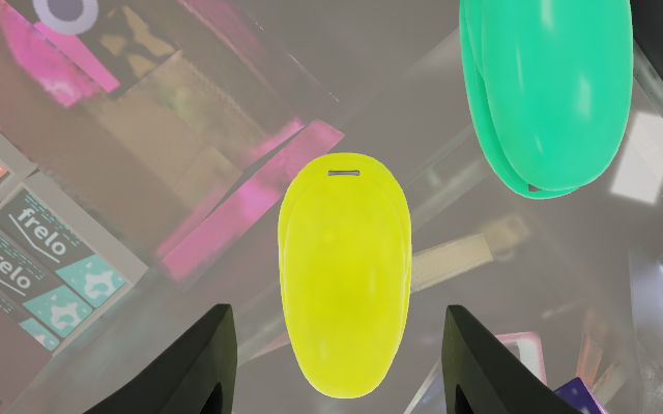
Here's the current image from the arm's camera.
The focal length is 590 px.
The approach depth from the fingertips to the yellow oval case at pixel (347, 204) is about 1.5 cm.
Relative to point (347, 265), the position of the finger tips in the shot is lower.
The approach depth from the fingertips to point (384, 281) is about 0.9 cm.
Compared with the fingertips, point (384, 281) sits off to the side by 0.9 cm to the right.
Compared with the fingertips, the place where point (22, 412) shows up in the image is lower.
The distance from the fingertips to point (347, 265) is 1.3 cm.
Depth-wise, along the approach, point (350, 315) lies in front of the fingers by 0.5 cm.
